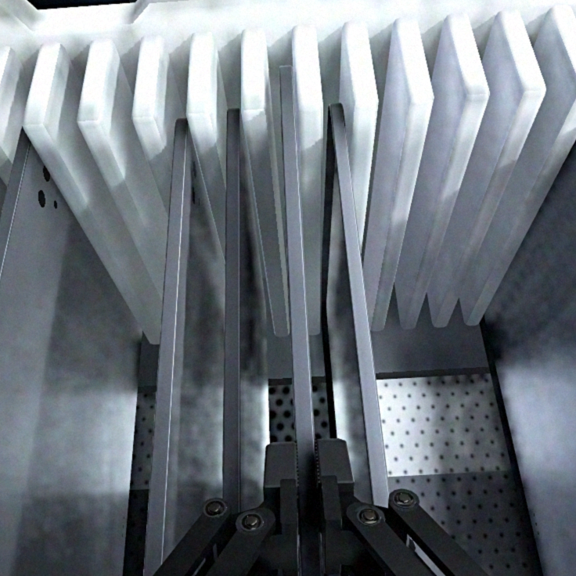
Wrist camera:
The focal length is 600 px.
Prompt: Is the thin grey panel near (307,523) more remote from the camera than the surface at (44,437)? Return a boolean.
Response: False

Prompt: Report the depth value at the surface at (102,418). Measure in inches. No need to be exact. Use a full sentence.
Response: Seen from the camera, the surface at (102,418) lies at a depth of 13in.

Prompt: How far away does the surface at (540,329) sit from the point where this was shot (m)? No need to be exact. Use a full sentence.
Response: In this image, the depth of the surface at (540,329) is roughly 0.34m.

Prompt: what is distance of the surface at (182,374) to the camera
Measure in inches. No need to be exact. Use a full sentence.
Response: The surface at (182,374) sits 9in from the camera.

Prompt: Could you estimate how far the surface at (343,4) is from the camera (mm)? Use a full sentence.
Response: The distance from the camera to the surface at (343,4) is 259mm.

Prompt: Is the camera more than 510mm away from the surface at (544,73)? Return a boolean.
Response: False

